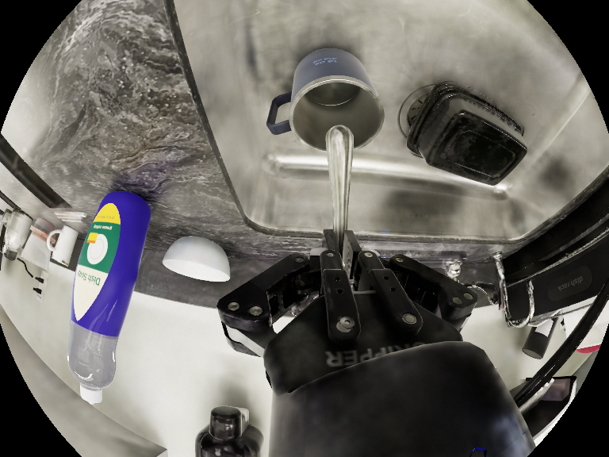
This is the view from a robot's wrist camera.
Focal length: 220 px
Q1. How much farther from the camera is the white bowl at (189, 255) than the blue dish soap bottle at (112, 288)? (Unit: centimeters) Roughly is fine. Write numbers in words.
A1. twelve centimetres

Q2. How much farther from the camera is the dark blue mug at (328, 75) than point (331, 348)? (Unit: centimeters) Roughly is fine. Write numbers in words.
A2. eight centimetres

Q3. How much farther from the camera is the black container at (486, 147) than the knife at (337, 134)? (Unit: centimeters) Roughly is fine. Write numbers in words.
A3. eight centimetres

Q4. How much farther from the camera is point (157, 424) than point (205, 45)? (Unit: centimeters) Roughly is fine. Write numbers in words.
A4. fourteen centimetres

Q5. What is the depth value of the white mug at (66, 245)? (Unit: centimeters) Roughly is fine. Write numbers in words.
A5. thirty-two centimetres

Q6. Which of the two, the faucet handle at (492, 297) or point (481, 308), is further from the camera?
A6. point (481, 308)

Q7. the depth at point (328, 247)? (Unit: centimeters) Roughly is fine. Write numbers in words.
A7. fourteen centimetres

